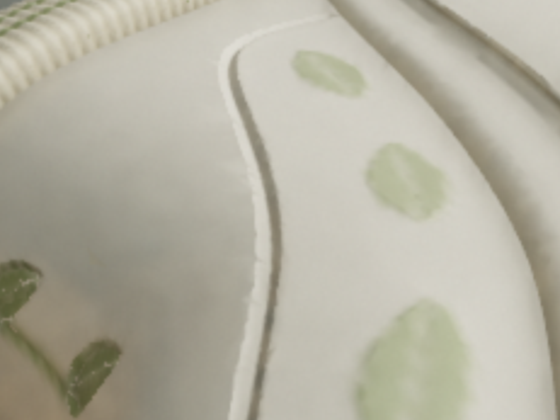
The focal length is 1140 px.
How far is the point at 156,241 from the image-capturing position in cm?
11.4

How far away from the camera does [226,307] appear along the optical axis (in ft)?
0.31

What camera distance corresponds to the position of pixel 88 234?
4.88 inches

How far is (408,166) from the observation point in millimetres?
114

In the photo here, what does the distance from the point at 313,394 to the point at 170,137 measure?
0.06m

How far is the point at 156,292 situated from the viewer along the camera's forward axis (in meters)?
0.11

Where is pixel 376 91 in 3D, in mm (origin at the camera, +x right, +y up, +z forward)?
(12, 14, 136)

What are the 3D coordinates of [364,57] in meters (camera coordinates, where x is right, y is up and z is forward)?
(0.011, 0.020, 0.148)

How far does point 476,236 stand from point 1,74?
8.0 cm

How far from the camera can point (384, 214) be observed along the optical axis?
0.338ft

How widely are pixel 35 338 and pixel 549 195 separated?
0.06m

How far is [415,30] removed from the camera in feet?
0.49

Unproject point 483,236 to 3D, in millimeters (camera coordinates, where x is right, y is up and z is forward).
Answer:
(18, -2, 98)

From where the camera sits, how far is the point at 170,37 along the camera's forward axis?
161 mm

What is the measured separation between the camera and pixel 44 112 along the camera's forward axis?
5.81 inches

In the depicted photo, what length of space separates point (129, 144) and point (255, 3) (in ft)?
0.16
